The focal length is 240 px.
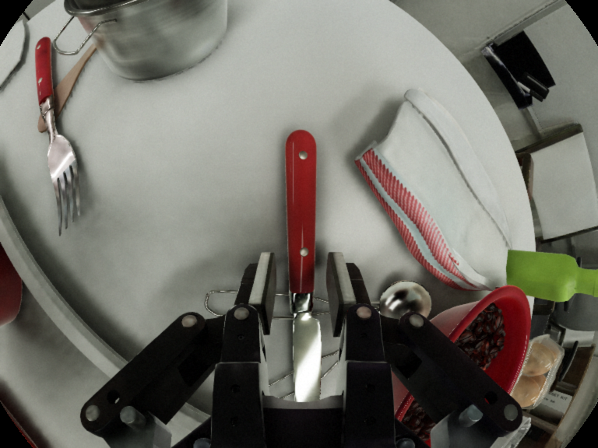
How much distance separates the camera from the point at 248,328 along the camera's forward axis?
7.2 centimetres

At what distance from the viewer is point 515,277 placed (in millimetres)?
143

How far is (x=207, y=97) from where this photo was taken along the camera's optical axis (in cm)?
12.1

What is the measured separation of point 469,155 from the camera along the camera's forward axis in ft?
0.456

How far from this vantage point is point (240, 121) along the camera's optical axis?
126mm

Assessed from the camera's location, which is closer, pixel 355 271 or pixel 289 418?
pixel 289 418

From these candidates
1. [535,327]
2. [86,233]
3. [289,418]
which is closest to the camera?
[289,418]

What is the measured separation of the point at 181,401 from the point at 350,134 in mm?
163

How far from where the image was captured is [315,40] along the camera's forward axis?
0.139m

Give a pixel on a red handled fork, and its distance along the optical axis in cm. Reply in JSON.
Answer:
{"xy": [61, 165], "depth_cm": 9.1}

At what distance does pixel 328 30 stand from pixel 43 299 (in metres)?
0.255

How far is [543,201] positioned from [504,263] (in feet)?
3.021

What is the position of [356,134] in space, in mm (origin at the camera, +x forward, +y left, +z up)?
(143, -37, 58)

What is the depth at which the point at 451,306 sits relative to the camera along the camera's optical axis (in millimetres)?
162

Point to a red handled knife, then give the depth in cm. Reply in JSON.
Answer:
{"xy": [309, 382], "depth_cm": 12.6}

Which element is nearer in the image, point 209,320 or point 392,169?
point 209,320

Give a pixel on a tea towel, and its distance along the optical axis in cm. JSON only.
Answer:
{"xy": [420, 184], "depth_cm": 11.0}

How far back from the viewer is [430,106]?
0.127 meters

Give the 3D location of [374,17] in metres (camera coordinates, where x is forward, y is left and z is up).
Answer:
(0.155, -0.069, 0.190)

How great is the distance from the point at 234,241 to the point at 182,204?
1.37 inches
